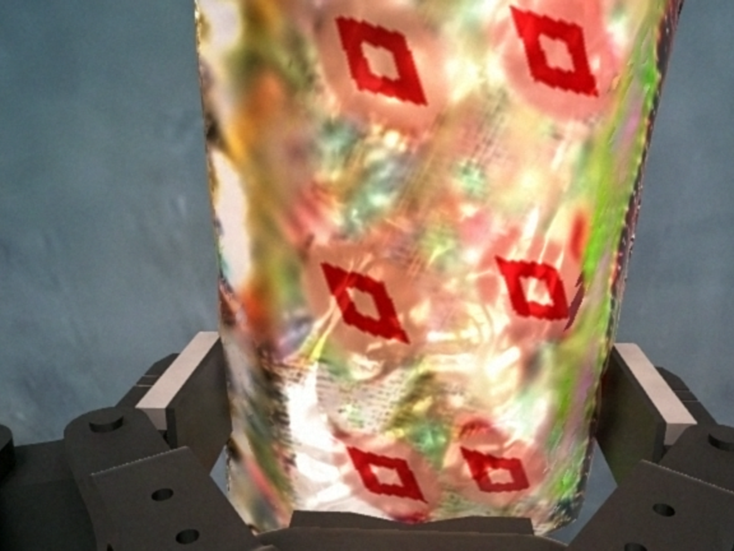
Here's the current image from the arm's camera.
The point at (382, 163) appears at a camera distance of 0.105 m.
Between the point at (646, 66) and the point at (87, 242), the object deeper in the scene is the point at (87, 242).
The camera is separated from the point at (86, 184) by 0.216 m.
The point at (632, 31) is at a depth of 0.103 m.
